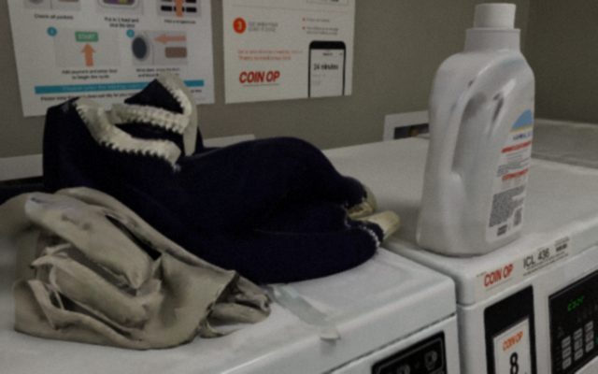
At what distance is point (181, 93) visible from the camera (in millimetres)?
624

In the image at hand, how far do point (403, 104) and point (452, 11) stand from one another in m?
0.370

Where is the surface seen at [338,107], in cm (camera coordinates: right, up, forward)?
(11.4, 23.0, 144.9)

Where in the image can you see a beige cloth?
(117, 280)

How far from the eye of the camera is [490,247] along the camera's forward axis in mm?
624

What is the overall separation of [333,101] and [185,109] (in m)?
0.859

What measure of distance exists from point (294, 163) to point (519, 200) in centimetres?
31.1

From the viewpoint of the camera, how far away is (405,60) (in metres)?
1.585

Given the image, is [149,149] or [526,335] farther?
[526,335]

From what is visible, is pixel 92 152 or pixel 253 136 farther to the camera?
pixel 253 136

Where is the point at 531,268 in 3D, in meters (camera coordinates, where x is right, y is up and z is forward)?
(0.296, -0.104, 0.643)

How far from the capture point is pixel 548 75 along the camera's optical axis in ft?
6.416

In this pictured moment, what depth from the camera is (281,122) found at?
52.46 inches

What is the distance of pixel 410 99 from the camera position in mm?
1642

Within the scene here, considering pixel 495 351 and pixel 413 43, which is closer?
pixel 495 351

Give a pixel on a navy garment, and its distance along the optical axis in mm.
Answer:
[270,204], 547 mm

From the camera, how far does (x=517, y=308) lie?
626 millimetres

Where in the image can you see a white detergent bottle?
(462, 121)

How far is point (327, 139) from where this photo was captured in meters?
1.448

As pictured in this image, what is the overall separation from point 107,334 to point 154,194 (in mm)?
158
